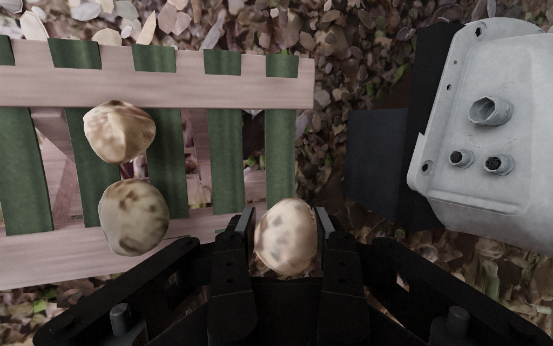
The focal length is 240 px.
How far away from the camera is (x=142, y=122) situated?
15.3 cm

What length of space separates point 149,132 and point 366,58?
0.353 m

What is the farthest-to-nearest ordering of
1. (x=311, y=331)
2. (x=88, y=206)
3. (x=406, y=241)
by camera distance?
(x=406, y=241) → (x=88, y=206) → (x=311, y=331)

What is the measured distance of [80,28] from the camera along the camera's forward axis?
282mm

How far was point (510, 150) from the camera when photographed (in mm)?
190

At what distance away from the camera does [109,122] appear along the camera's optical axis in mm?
145

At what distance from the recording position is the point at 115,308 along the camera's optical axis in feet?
0.237

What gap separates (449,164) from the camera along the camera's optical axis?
0.776 ft

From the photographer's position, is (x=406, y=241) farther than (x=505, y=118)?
Yes

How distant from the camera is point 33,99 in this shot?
162 mm

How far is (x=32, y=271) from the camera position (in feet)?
0.596

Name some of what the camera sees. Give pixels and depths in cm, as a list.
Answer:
- garlic bulb (285, 251): 12.7 cm

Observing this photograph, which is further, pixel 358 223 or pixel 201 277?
pixel 358 223

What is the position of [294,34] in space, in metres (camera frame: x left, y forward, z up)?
(-0.025, 0.343, 0.195)

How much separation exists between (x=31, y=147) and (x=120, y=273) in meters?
0.244

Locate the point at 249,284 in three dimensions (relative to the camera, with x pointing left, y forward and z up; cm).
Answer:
(0.8, 7.4, -3.4)

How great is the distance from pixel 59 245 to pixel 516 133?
0.357 meters

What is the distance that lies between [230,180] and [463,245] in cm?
50.9
